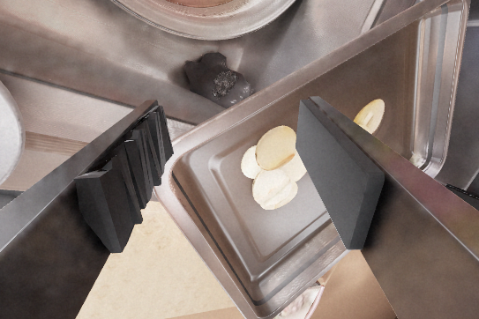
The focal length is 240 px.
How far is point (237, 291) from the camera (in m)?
0.224
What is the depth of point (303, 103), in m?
0.078
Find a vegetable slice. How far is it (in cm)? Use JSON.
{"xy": [273, 185], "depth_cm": 23.4}
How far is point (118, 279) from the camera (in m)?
1.277
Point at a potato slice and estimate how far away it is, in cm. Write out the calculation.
Location: (374, 111)
Edge pixels: (365, 124), (382, 100)
Size in pixels = √((382 − 365)² + (124 − 100)²) = 29 px
Real size ≈ 3.4 cm
Distance from the camera = focal length × real size ÷ size in pixels = 240 × 3.4 ÷ 29 = 28.1 cm
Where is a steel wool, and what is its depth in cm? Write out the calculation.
Location: (226, 82)
Edge pixels: (217, 98), (230, 71)
Size in pixels = √((230 − 217)² + (98 − 71)²) = 30 px
Real size ≈ 4.8 cm
Distance from the camera = focal length × real size ÷ size in pixels = 240 × 4.8 ÷ 30 = 38.4 cm
